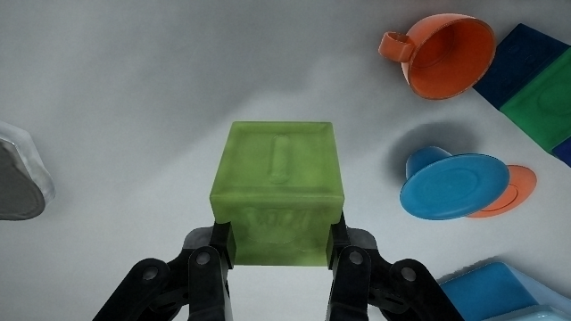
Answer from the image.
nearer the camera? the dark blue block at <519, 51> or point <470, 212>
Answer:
The dark blue block at <519, 51> is closest.
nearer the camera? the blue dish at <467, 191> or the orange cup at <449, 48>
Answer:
The orange cup is closest.
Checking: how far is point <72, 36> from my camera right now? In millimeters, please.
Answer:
The depth is 227 millimeters.
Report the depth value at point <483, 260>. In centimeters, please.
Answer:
Close to 45.7 centimeters.
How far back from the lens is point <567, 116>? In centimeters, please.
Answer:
The depth is 16.9 centimeters.
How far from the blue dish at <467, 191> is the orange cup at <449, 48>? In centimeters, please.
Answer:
Straight line: 14.3 centimeters.
